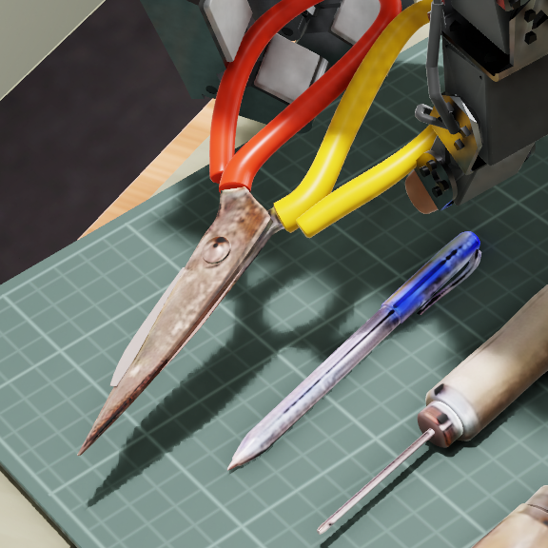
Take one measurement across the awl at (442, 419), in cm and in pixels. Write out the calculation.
Physical size: about 1.9 cm
Edge pixels: (426, 401), (461, 440)
Apparent size = sqrt((461 - 426)^2 + (440 - 401)^2) = 52 px
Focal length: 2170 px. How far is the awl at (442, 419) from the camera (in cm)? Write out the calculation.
Distance from the camera = focal length * physical size / apparent size = 2170 * 1.9 / 52 = 79.3 cm
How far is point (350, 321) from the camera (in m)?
0.839
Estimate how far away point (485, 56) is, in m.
0.699
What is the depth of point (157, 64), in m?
2.264
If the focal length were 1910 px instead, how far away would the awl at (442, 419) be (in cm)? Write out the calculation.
Distance from the camera = focal length * physical size / apparent size = 1910 * 1.9 / 52 = 69.8 cm
